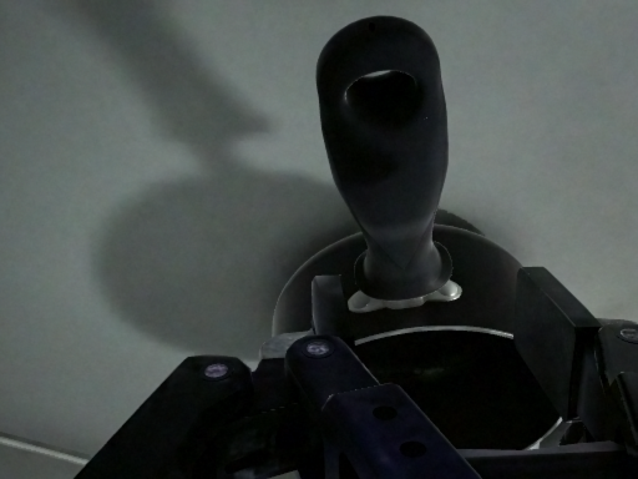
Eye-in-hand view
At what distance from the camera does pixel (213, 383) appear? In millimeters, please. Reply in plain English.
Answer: Along the camera's viewing axis, pixel (213, 383) is 114 mm out.
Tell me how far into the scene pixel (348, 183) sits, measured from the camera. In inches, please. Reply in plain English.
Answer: From where the picture was taken, pixel (348, 183) is about 7.3 in away.
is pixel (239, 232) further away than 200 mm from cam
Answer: Yep
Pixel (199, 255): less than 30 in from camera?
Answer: Yep
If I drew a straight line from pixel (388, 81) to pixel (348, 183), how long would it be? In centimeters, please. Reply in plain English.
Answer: distance from pixel (388, 81) to pixel (348, 183) is roughly 3.0 cm
